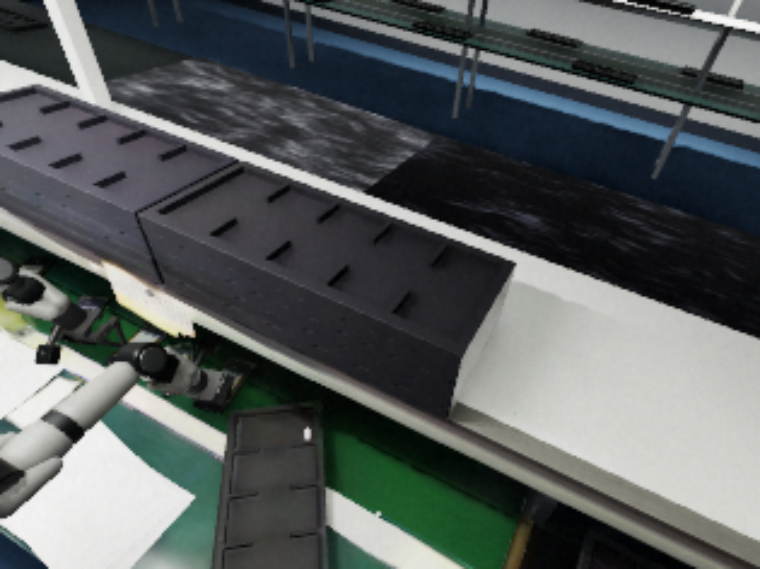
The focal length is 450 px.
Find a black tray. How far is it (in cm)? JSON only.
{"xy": [285, 440], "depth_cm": 99.7}
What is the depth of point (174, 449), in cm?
97.8
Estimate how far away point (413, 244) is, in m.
0.66
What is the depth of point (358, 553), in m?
0.88
